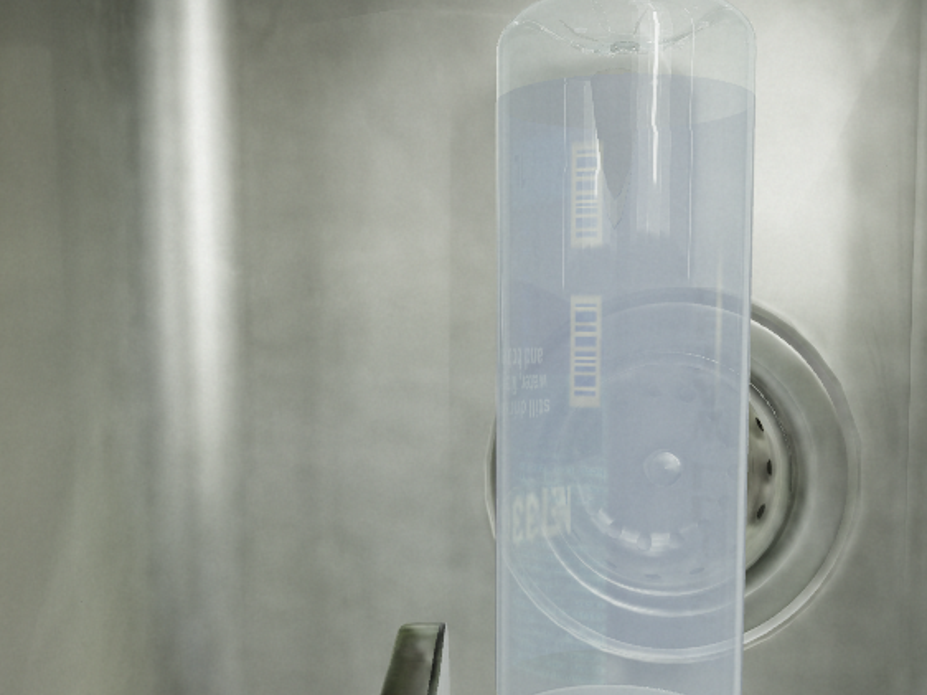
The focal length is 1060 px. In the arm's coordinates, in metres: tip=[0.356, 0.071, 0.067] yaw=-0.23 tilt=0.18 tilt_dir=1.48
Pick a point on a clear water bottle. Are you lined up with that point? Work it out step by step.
Clear water bottle: at (635, 558)
Where the gripper would land: (656, 527)
Error right in the picture: about -0.005 m
Error up in the picture: about -0.007 m
Picture right, in the arm's axes = (cos(yaw), sin(yaw)) = (cos(-0.23), sin(-0.23)) = (0.974, -0.228)
Picture up, in the arm's axes = (-sin(yaw), cos(yaw)) = (0.228, 0.974)
Move = error right * picture right + error up * picture up = -0.005 * (0.974, -0.228) + (-0.007) * (0.228, 0.974) = (-0.006, -0.006) m
New position = tip + move = (0.356, 0.071) + (-0.006, -0.006) = (0.350, 0.065) m
Distance to move = sqrt((-0.006)^2 + (-0.006)^2) = 0.008 m
Lined up (within 0.02 m)? 0.008 < 0.02, so yes
